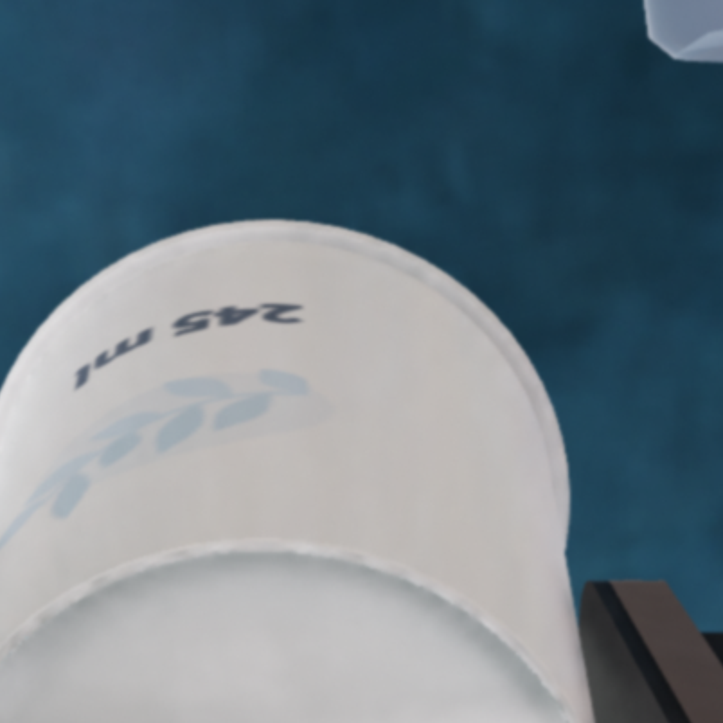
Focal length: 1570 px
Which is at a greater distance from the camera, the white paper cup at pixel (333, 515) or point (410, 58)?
point (410, 58)
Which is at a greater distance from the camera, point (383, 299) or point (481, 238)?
point (481, 238)
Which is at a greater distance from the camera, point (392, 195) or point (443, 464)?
point (392, 195)
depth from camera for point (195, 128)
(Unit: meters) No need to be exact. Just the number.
0.27
